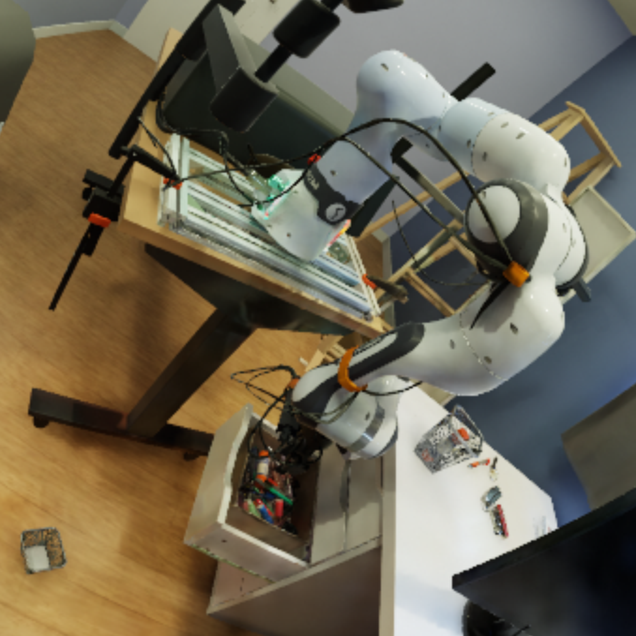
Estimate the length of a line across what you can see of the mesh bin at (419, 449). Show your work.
Actual span ≈ 9.0 cm
Opposite edges: (435, 426), (463, 461)
Span in pixels = sqrt((463 - 435)^2 + (461 - 426)^2) = 45 px
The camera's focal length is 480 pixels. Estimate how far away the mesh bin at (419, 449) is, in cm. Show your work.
Depth = focal length * actual span / span in pixels = 480 * 9.0 / 45 = 96.0 cm
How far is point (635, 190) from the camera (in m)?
1.80
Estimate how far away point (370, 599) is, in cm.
99.6
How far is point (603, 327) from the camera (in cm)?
159.8
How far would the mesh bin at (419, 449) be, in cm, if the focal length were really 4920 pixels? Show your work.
Depth = focal length * actual span / span in pixels = 4920 * 9.0 / 45 = 984.0 cm
